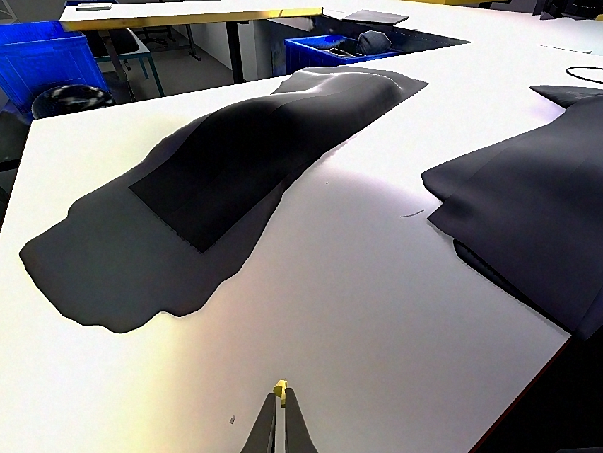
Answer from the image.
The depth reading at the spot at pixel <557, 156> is 0.274 metres.
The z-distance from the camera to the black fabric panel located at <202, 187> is 0.242 metres.
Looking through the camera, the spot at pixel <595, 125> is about 0.335 metres away.
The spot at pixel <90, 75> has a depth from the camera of 0.996 metres.
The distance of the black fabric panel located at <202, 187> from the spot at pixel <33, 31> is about 1.659 metres.
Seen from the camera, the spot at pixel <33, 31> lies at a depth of 1.077 metres.
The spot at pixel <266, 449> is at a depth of 0.078 metres.
